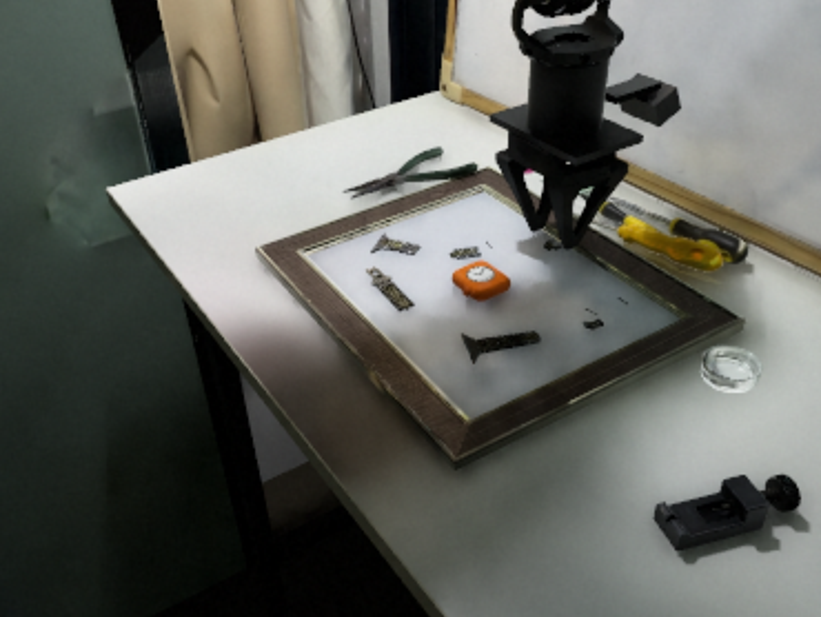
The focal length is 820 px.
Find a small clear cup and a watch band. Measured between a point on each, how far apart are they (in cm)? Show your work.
Small clear cup: pixel (715, 360), depth ≈ 56.9 cm
Watch band: pixel (524, 340), depth ≈ 59.3 cm
Gap across the image ≈ 12.9 cm
Depth gap = 59.3 - 56.9 = 2.4 cm
Straight-line distance = sqrt(gap across the image^2 + depth gap^2) = sqrt(12.9^2 + 2.4^2) = 13.1 cm
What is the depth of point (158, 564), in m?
1.249
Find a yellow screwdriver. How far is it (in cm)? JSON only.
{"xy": [711, 256], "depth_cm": 64.3}
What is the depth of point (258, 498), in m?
1.101
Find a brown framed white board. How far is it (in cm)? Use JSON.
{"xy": [571, 380], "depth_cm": 55.3}
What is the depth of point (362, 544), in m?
1.385
